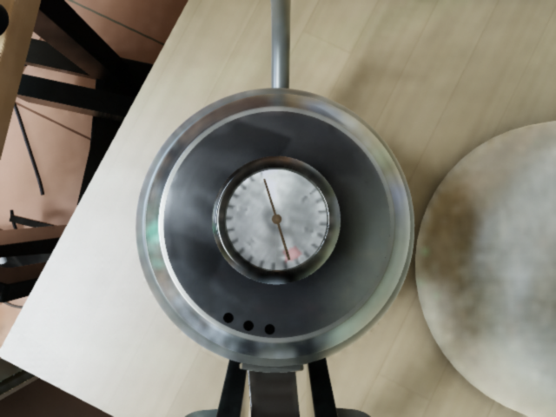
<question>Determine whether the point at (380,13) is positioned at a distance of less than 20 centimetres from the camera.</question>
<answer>No.</answer>
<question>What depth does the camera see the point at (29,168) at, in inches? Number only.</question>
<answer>46.6</answer>
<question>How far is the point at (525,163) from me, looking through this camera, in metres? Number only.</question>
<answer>0.216</answer>
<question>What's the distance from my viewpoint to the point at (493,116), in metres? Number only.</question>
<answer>0.266</answer>
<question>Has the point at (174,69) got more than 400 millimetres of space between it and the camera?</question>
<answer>No.</answer>
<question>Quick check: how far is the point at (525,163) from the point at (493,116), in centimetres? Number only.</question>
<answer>6.3</answer>
